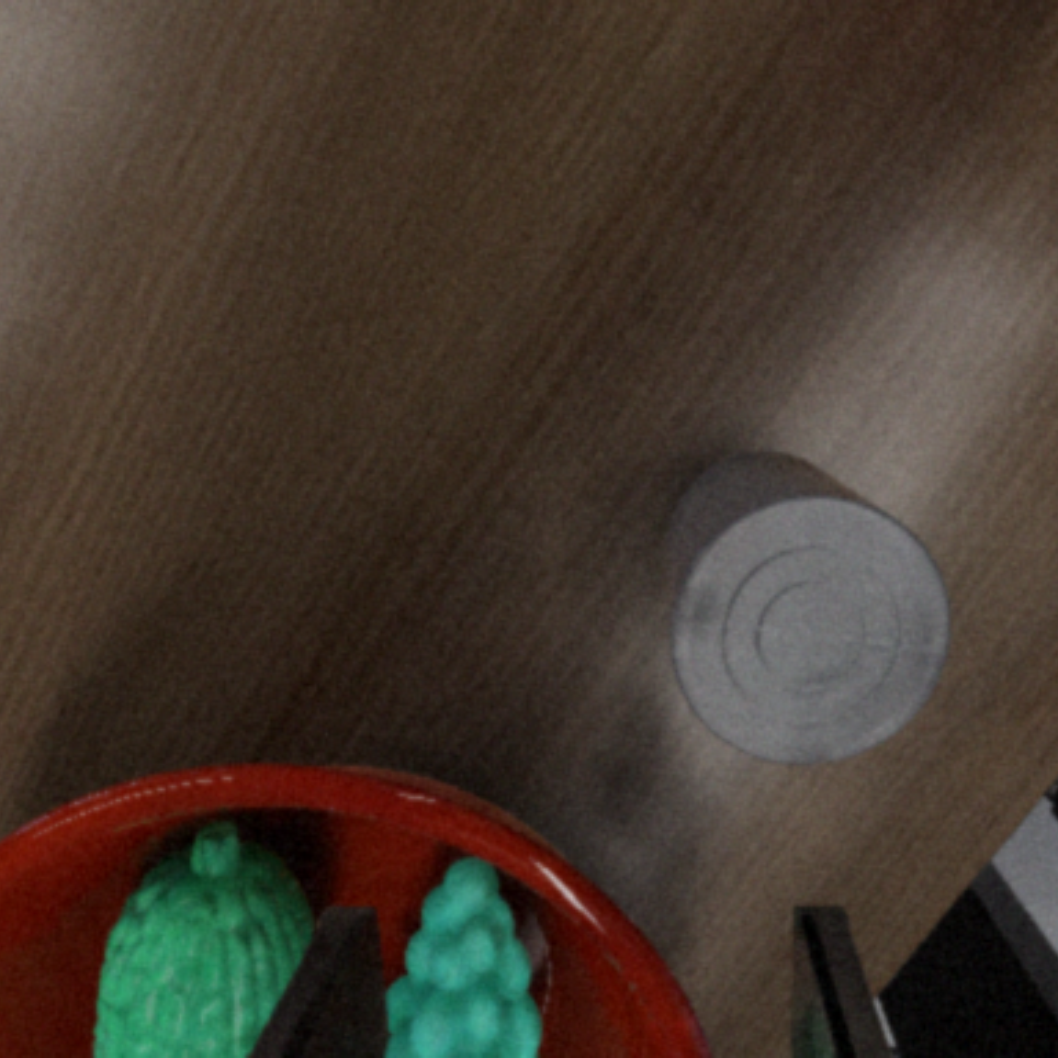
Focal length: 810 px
The breadth of the grey cylinder is about 1.6 in.
Looking through the camera, the grey cylinder is about 4.8 in away.
